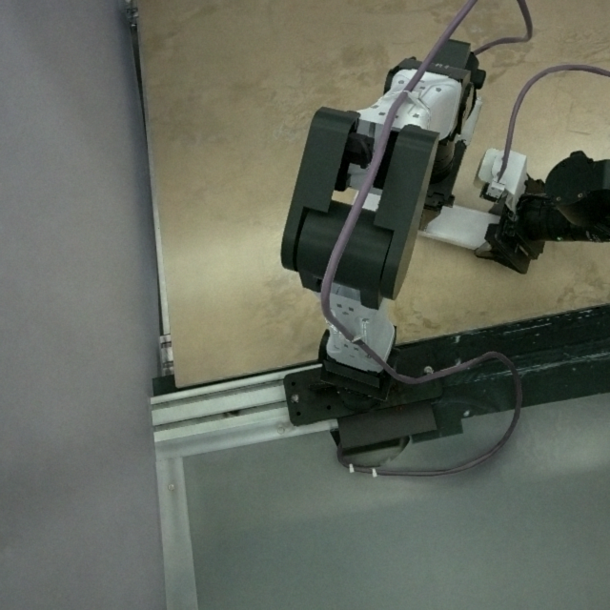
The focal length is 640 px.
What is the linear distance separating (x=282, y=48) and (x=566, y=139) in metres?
0.46

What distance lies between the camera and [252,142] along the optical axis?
995 mm

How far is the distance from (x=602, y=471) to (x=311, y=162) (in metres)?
0.57

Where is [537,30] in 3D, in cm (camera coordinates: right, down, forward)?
(35.2, -41.6, 97.6)

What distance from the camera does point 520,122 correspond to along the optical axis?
93.8 centimetres

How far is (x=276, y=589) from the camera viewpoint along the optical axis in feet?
2.64

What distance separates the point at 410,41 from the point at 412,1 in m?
0.07

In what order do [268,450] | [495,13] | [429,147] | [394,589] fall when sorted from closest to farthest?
[429,147], [394,589], [268,450], [495,13]

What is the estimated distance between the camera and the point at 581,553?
2.506 feet

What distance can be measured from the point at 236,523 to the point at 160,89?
2.249 ft

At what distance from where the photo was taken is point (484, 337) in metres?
0.86

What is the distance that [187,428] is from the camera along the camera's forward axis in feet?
2.90

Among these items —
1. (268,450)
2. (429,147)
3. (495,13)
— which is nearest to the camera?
(429,147)

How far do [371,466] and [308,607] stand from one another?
0.19 meters

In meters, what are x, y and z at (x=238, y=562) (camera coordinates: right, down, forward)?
(-0.084, 0.328, 0.821)

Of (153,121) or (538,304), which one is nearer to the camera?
(538,304)

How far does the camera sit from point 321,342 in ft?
2.42

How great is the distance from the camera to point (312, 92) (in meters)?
1.00

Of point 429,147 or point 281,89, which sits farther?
point 281,89

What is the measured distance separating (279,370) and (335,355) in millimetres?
230

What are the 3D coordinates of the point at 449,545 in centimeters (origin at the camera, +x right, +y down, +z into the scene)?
(17.7, 29.4, 78.9)

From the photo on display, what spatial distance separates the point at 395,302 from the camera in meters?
0.89

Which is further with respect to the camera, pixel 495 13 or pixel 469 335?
pixel 495 13
